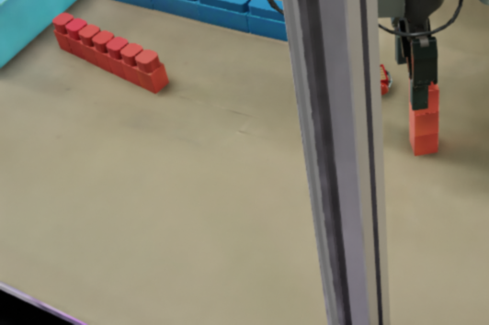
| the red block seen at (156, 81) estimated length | 0.07 meters |
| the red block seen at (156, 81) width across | 0.04 meters |
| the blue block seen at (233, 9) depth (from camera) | 1.28 meters |
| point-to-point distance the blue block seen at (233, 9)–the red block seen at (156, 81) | 0.18 meters |
